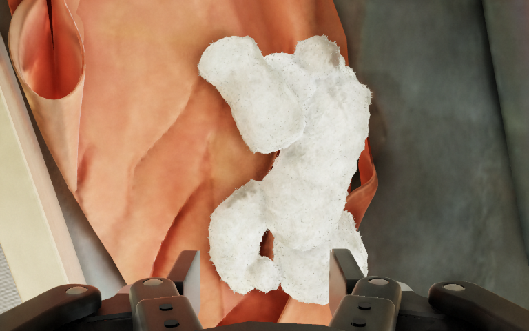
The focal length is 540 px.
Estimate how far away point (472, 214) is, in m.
0.516
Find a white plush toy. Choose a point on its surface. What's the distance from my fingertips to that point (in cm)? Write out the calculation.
Where the fingertips would meet: pixel (264, 275), depth ≈ 19.2 cm
White plush toy: pixel (317, 87), depth ≈ 34.6 cm
Ahead = object depth - fingertip depth = 34.6 - 19.2 = 15.4 cm
Right of the fingertips ≈ 3.3 cm
Down from the fingertips ≈ -8.9 cm
Total distance = √(ahead² + right² + down²) = √(15.4² + 3.3² + (-8.9)²) = 18.1 cm
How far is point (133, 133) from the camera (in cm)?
35.3
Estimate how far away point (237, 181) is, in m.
0.372
